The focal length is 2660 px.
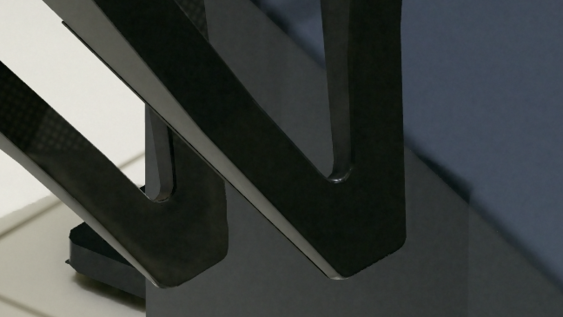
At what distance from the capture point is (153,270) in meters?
0.474

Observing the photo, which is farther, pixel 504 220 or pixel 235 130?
pixel 504 220

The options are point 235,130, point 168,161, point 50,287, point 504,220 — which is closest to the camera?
point 235,130

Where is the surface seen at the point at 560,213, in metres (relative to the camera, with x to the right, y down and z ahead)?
(0.047, 0.009, 0.451)

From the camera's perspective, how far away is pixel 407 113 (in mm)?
484

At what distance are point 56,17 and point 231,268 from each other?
503 millimetres

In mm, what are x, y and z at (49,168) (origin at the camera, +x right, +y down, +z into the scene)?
(-41, 2, 467)

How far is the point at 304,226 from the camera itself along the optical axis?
0.408m

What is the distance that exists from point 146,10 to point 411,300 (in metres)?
0.117

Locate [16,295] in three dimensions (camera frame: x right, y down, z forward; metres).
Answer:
(-0.086, 0.045, 0.866)

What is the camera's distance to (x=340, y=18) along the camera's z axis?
0.411m

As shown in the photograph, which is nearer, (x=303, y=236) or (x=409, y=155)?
(x=303, y=236)

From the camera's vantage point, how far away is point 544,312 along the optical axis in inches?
17.24

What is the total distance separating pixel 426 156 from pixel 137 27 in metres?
0.097

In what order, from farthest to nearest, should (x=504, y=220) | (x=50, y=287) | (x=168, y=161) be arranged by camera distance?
(x=50, y=287)
(x=168, y=161)
(x=504, y=220)

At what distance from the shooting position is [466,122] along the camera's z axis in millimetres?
481

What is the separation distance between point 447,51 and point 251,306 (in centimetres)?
8.3

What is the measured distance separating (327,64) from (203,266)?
7.4cm

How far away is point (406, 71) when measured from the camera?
19.65 inches

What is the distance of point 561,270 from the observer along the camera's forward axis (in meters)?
0.434

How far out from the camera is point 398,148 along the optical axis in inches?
16.33

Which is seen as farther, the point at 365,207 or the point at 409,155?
the point at 409,155

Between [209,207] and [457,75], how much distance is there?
55 millimetres
